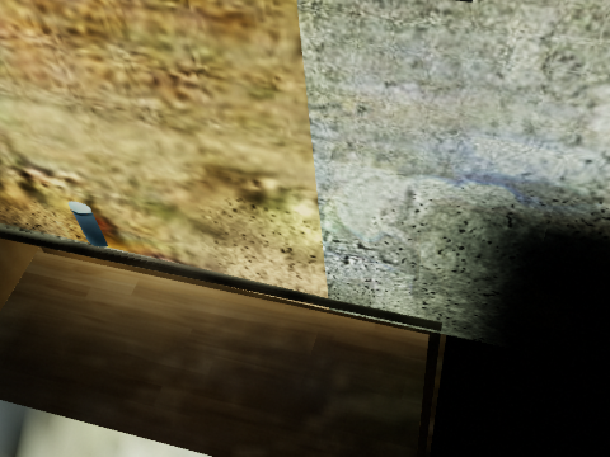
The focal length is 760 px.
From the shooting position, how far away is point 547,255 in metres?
0.941

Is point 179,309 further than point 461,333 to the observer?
Yes

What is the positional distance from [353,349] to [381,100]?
141.6cm

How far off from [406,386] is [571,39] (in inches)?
59.26

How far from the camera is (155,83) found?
0.903 m

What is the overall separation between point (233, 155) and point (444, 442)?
850 mm

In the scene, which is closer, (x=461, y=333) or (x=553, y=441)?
(x=461, y=333)

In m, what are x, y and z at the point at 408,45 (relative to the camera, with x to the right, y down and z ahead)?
(0.102, -0.181, 0.745)

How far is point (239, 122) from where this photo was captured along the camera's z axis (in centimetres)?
91.3

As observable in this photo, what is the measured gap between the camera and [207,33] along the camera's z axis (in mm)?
814

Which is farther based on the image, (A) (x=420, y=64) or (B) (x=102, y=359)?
(B) (x=102, y=359)

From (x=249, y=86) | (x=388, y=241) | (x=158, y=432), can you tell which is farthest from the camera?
(x=158, y=432)

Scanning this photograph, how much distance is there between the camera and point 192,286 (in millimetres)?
2321

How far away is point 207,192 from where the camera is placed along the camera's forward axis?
1051 millimetres

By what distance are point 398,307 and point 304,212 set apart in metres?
0.235

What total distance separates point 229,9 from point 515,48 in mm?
289

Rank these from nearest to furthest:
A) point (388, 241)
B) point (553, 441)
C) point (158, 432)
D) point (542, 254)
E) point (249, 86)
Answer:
point (249, 86), point (542, 254), point (388, 241), point (553, 441), point (158, 432)

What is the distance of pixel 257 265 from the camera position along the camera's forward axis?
1.168m

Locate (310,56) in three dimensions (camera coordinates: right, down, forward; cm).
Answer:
(0.6, -18.0, 79.4)

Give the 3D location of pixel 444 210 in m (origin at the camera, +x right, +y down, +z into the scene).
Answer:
(0.171, -0.023, 0.929)

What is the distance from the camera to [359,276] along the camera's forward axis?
1.104 metres

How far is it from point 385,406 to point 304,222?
113.1 centimetres

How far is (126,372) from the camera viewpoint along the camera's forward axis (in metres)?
2.161
